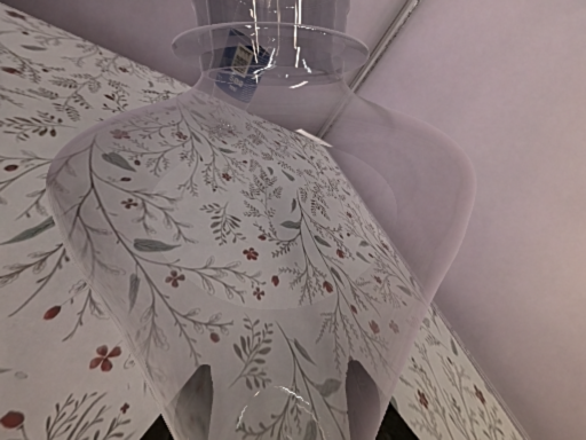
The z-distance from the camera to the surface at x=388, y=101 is 519 millimetres.
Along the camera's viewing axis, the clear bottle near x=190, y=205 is 65 millimetres out.
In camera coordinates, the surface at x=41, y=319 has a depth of 128 millimetres.
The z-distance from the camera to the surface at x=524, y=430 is 301 millimetres.
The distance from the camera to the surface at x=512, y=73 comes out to 348 millimetres.
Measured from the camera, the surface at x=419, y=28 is 477 millimetres away.
